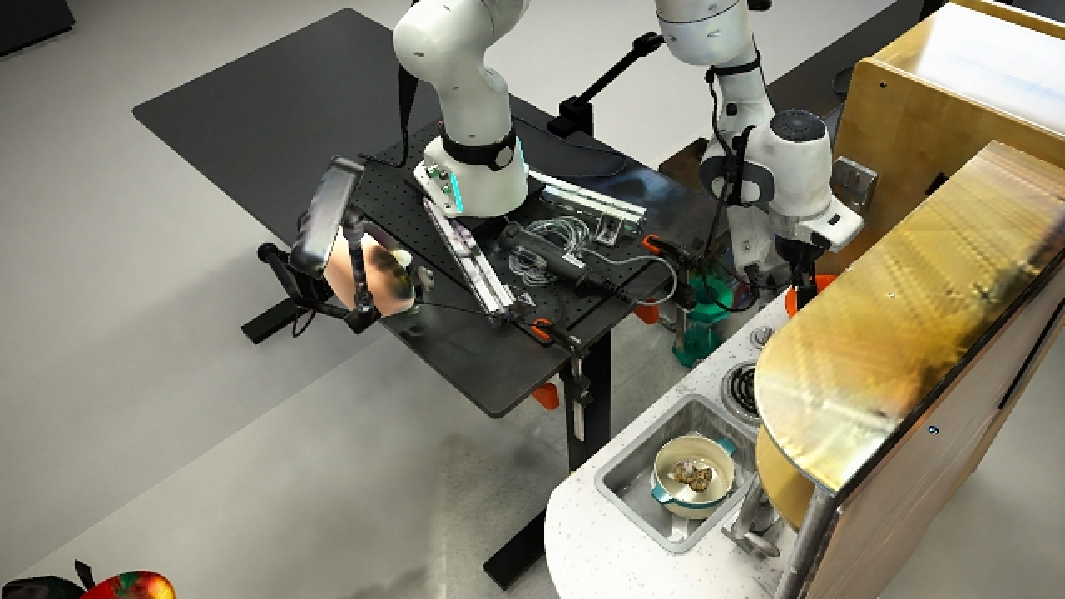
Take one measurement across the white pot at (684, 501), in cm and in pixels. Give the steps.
Real span ≈ 13.4 cm
Opposite edges: (690, 519), (696, 436)
Apparent span = √((696 − 690)² + (519 − 436)²) = 83 px
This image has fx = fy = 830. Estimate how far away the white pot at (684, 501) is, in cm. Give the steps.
Depth = focal length × real span / apparent span = 830 × 13.4 / 83 = 134.0 cm
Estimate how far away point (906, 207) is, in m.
1.315
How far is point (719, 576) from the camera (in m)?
1.179
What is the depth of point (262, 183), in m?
1.643
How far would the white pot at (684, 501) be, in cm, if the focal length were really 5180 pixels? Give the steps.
Depth = focal length × real span / apparent span = 5180 × 13.4 / 83 = 836.3 cm
